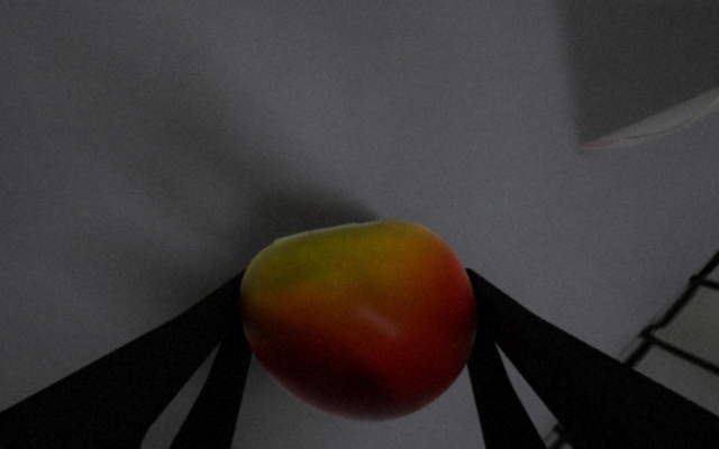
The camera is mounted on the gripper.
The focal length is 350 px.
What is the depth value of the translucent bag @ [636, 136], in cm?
16.5
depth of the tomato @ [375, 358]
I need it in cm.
7.3
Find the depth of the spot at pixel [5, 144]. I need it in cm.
12.5
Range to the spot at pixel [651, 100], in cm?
18.8
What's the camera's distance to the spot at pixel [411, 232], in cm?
8.7
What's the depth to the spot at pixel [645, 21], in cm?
17.6
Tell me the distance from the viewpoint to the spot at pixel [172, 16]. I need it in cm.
12.9
